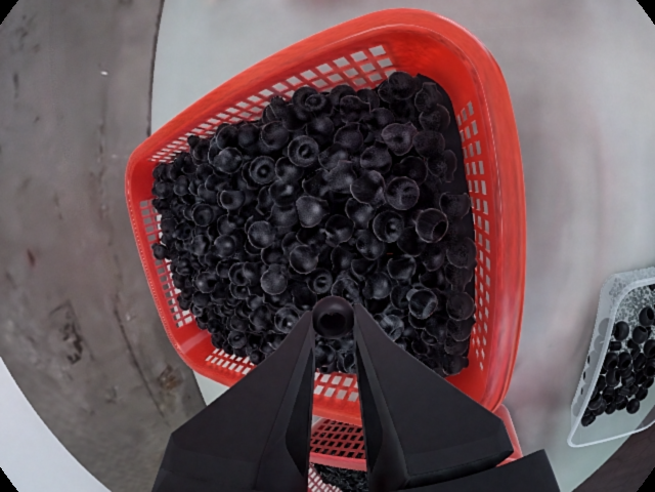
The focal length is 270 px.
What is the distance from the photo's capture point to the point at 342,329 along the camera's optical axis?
0.343 feet

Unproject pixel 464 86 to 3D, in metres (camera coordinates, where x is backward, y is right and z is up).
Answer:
(-0.103, 0.065, 0.076)

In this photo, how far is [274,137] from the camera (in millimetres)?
150

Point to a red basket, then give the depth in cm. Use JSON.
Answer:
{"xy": [422, 39], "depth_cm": 9.5}

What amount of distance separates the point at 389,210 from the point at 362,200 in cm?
2.5

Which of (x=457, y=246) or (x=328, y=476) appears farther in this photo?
(x=328, y=476)

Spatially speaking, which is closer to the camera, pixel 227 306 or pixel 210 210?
pixel 210 210

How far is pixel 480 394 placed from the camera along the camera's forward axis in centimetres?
13.0

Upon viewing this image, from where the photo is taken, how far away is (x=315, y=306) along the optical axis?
105 mm

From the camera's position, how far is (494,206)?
0.332 ft

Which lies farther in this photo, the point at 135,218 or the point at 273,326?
the point at 135,218

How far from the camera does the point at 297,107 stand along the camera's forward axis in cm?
14.4

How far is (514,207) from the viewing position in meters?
0.095

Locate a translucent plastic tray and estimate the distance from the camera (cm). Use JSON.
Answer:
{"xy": [613, 283], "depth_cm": 12.2}

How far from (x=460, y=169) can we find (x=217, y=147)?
15.4 centimetres

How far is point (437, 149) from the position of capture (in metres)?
0.132

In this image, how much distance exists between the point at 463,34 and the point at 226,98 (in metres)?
0.138

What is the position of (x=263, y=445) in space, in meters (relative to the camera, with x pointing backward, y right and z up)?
(-0.037, -0.011, -0.034)

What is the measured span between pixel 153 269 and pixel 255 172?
0.646ft
